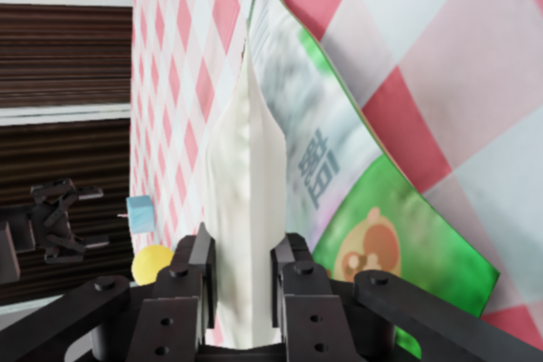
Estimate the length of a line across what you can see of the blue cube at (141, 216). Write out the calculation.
Physical size ≈ 6.6 cm
Opposite edges: (139, 196), (143, 233)
Size in the image = √((143 − 139)² + (233 − 196)²) = 37 px
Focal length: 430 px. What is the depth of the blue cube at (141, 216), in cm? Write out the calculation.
Depth = focal length × physical size / size in the image = 430 × 6.6 / 37 = 76.7 cm
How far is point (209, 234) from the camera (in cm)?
14.2
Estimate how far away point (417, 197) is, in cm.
12.0
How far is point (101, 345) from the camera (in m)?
0.109
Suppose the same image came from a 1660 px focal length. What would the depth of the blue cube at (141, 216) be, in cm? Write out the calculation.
Depth = focal length × physical size / size in the image = 1660 × 6.6 / 37 = 296.1 cm
